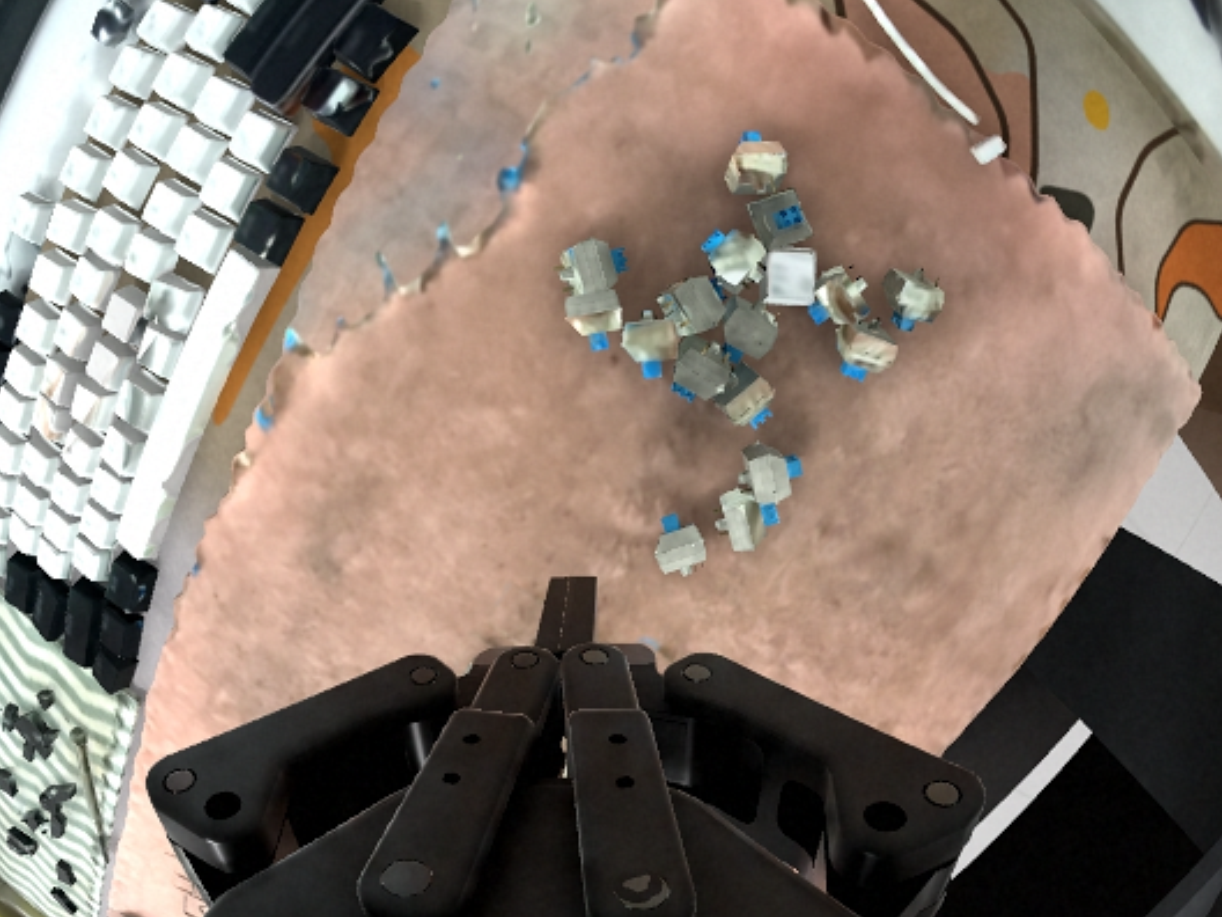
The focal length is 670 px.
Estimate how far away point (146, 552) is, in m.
0.196
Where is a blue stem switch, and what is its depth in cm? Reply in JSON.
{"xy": [757, 177], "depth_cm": 16.0}
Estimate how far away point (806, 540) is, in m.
0.204
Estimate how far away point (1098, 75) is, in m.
0.161
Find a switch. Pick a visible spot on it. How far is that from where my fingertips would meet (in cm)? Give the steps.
Where the fingertips would meet: at (575, 612), depth ≈ 16.5 cm
Switch: at (753, 524), depth ≈ 18.7 cm
Forward = object depth − fingertip depth = 18.7 − 16.5 = 2.2 cm
Right of the fingertips ≈ 4.9 cm
Down from the fingertips ≈ -2.1 cm
Straight-line distance = √(forward² + right² + down²) = √(2.2² + 4.9² + (-2.1)²) = 5.8 cm
